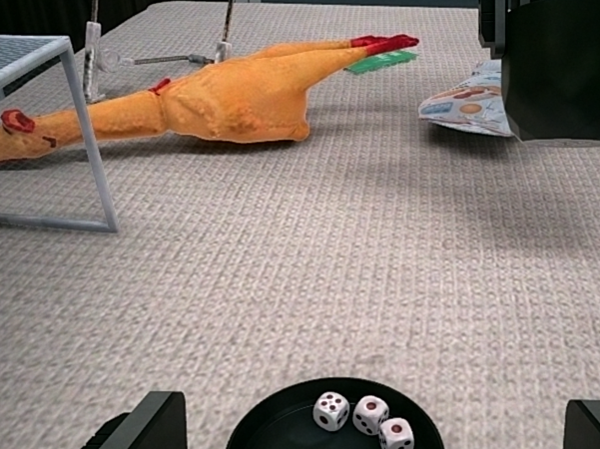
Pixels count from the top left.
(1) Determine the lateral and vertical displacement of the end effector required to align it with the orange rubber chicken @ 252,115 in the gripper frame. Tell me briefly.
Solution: About 3 inches left and 3 inches up.
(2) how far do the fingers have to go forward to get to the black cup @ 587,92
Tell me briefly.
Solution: Roughly 7 inches.
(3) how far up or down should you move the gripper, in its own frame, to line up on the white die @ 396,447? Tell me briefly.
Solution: Shift 2 inches down.
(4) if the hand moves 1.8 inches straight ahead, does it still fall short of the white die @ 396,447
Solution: yes
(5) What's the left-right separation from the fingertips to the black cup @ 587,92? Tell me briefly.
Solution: From here, 4 inches right.
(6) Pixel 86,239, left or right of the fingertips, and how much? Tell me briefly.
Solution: I'd say 7 inches left.
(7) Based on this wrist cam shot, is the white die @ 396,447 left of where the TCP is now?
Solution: no
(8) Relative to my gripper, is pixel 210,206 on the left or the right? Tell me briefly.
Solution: Confirmed: left.
